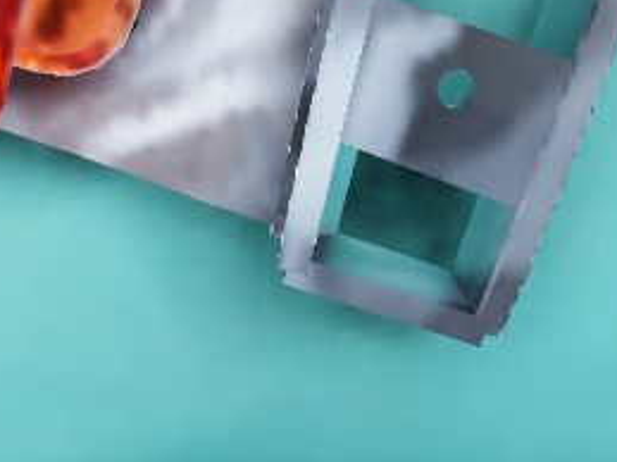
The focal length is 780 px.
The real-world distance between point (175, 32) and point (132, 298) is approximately 2.9 centimetres.
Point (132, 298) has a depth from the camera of 8.3 centimetres.
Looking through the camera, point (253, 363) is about 8.4 centimetres away.
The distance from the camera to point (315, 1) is 6.5 centimetres.
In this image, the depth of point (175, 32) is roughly 6.7 centimetres.
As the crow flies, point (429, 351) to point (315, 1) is 3.8 centimetres.
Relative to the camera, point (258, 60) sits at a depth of 6.6 centimetres.
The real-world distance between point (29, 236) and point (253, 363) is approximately 2.7 centimetres.
